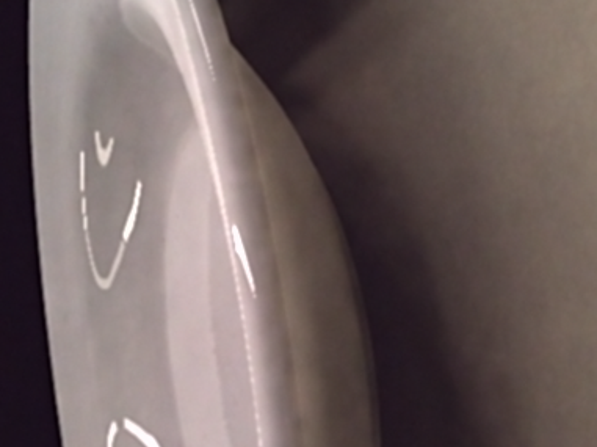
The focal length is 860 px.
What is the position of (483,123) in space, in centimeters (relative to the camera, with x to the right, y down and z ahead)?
(2.3, -1.2, 10.9)

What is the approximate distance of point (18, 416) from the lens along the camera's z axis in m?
1.476

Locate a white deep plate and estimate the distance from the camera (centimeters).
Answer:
[223,413], 19.3 centimeters

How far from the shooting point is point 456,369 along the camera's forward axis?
0.118m

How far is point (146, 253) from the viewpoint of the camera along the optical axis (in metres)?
0.237

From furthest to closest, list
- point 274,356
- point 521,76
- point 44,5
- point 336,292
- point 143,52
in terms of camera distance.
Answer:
point 44,5 → point 143,52 → point 336,292 → point 521,76 → point 274,356

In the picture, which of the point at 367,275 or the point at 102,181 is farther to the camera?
the point at 102,181

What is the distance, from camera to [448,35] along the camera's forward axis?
11.5 cm

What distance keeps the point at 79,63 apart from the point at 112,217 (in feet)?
0.154

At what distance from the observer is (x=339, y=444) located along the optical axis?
0.115m

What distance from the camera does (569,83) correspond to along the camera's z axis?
3.69 inches

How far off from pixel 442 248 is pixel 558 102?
0.030 metres

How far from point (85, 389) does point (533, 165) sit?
0.185 metres

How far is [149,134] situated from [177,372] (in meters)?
0.064

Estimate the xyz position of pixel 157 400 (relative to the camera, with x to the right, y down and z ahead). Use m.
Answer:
(-0.040, 0.050, 0.241)

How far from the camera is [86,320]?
24.9cm

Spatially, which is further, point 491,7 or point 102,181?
point 102,181

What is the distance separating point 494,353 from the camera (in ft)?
0.360
